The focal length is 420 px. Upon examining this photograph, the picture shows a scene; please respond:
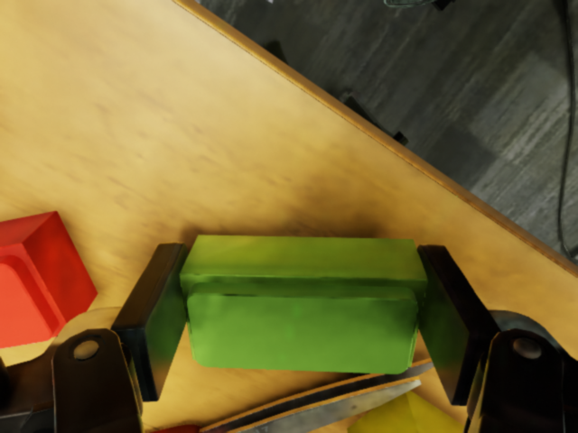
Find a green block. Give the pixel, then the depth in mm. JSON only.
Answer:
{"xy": [236, 281], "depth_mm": 109}

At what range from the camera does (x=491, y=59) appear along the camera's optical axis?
36.15 inches

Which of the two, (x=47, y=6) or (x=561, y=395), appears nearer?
(x=561, y=395)

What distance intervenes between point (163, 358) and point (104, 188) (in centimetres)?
5.5

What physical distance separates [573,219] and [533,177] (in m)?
0.180

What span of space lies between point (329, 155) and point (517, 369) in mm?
70

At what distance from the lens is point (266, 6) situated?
0.873 metres

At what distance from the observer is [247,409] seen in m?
0.165

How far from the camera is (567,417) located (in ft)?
0.231

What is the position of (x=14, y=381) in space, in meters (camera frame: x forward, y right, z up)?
(0.076, -0.049, -0.030)

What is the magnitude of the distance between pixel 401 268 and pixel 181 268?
0.058 m

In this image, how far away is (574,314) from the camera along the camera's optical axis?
14.4cm

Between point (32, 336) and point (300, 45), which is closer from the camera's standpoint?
point (32, 336)

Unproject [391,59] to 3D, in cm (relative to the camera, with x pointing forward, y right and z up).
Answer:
(91.8, 22.4, 34.4)

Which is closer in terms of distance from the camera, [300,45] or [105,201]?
[105,201]

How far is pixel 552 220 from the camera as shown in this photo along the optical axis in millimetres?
1093

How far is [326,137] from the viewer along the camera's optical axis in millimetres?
116

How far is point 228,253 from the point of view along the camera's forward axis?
0.117 meters
